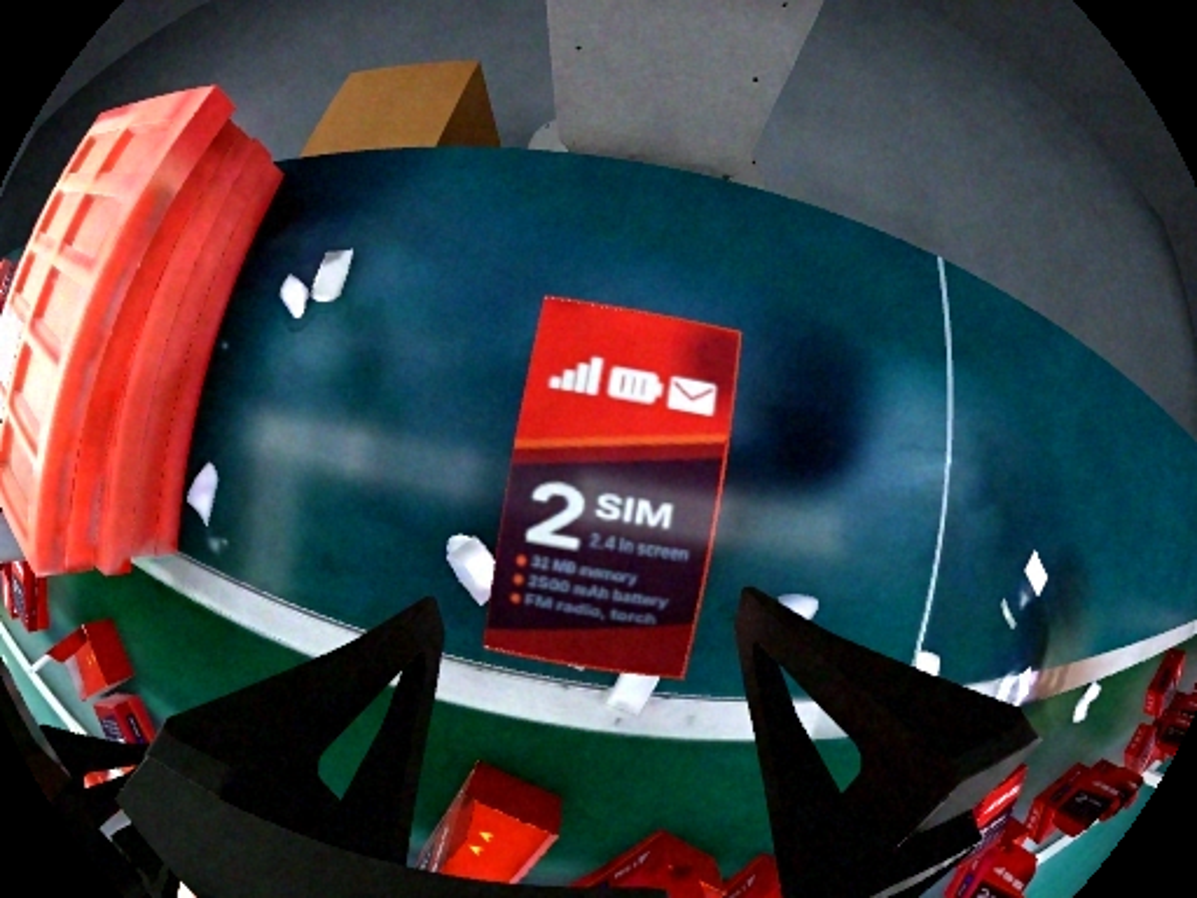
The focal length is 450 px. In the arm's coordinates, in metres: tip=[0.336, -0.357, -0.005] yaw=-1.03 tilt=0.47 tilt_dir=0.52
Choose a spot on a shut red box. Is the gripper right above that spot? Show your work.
Shut red box: at (613, 419)
Spot straight below the gripper: (588, 574)
Error right in the picture ≈ 0.009 m
Error up in the picture ≈ 0.058 m
Picture right, in the arm's axes = (cos(yaw), sin(yaw)) = (cos(-1.03), sin(-1.03)) = (0.515, -0.857)
Picture up, in the arm's axes = (-sin(yaw), cos(yaw)) = (0.857, 0.515)
Move = error right × picture right + error up × picture up = 0.009 × (0.515, -0.857) + 0.058 × (0.857, 0.515) = (0.054, 0.022) m
New position = tip + move = (0.336, -0.357) + (0.054, 0.022) = (0.390, -0.335) m
Length of the move = √(0.054² + 0.022²) = 0.058 m
Lined up (within 0.02 m)? 0.058 ≥ 0.02, so no
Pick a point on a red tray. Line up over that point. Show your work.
Red tray: at (157, 452)
Spot straight below the gripper: (588, 574)
Error right in the picture ≈ -0.398 m
Error up in the picture ≈ 0.055 m
Picture right, in the arm's axes = (cos(yaw), sin(yaw)) = (cos(-1.03), sin(-1.03)) = (0.515, -0.857)
Picture up, in the arm's axes = (-sin(yaw), cos(yaw)) = (0.857, 0.515)
Move = error right × picture right + error up × picture up = -0.398 × (0.515, -0.857) + 0.055 × (0.857, 0.515) = (-0.158, 0.369) m
New position = tip + move = (0.336, -0.357) + (-0.158, 0.369) = (0.178, 0.012) m
Length of the move = √((-0.158)² + 0.369²) = 0.401 m
Already lined up (within 0.02 m)? 0.401 ≥ 0.02, so no
